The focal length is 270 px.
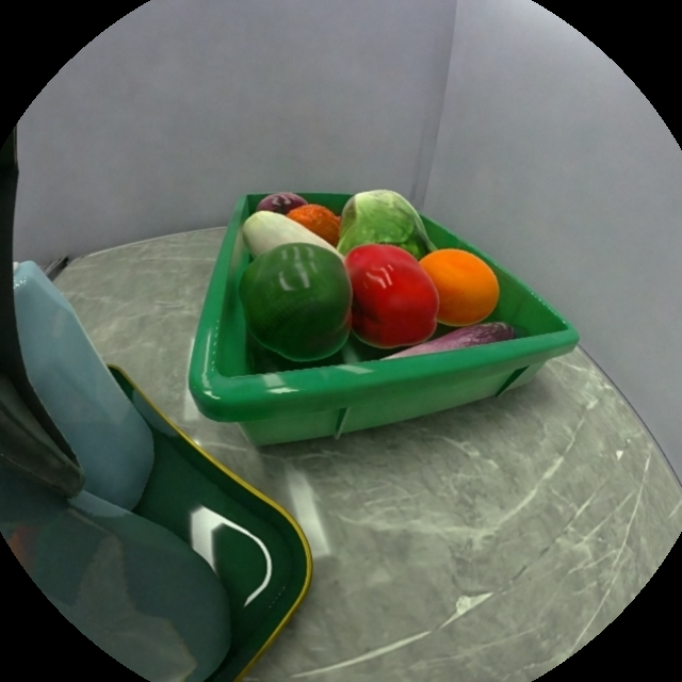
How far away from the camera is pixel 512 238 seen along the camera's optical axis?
328mm

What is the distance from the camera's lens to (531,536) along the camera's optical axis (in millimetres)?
97

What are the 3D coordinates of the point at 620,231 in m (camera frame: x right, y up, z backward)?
(0.312, 0.122, -0.164)

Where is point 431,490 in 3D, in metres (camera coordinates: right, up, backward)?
(0.048, -0.080, -0.123)

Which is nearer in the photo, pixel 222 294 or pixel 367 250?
pixel 222 294

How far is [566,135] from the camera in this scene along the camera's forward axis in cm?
18.2

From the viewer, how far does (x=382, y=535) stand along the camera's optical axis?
0.343 feet

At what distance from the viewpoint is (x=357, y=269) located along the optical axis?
18.2cm

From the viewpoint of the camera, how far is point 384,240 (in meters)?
0.246

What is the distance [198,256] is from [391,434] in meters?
0.314

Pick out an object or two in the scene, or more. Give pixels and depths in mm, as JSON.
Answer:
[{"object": "red bell pepper", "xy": [382, 310], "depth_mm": 163}, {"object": "green bell pepper", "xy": [279, 301], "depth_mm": 133}]

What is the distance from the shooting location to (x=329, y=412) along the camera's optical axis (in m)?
0.124

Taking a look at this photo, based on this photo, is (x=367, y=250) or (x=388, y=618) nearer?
(x=388, y=618)

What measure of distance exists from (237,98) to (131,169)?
0.210 m

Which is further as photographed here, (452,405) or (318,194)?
(318,194)

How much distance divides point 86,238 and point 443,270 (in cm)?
58.9

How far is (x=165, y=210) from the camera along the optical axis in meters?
0.362

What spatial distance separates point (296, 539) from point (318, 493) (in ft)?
0.113
